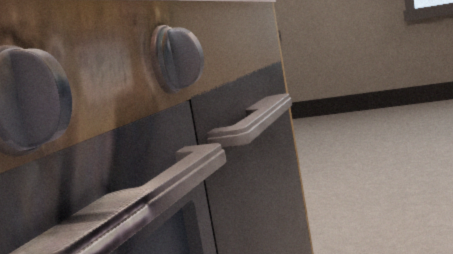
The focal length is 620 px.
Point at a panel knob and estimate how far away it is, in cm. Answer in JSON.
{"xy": [35, 81], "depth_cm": 29.5}
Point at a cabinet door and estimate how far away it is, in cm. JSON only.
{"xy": [255, 211], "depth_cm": 67.6}
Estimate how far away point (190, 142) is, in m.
0.523
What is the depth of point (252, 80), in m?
0.732
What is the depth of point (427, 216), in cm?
165.0
